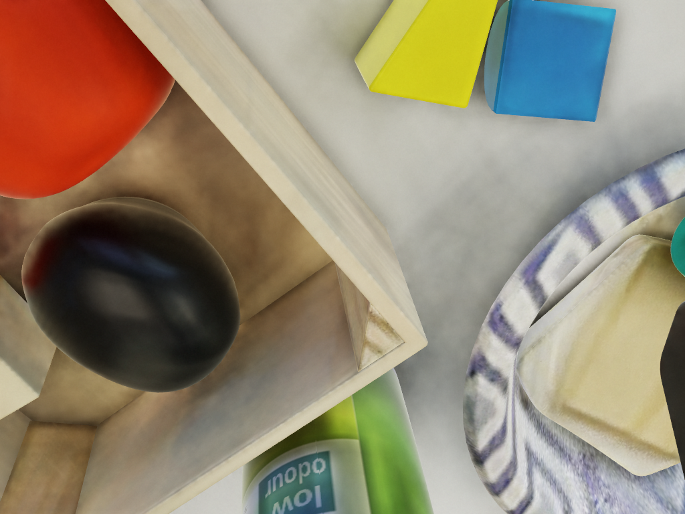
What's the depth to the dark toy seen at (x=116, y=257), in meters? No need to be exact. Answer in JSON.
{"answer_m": 0.18}

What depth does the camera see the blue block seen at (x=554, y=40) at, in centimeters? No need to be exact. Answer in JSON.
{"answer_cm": 20}

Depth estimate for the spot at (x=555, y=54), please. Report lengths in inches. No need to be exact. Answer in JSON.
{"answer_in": 8}

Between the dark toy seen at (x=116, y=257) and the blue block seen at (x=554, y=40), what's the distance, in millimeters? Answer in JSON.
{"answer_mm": 122}

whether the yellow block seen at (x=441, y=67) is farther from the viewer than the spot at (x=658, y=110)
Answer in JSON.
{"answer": false}

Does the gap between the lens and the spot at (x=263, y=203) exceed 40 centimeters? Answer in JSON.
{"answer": false}

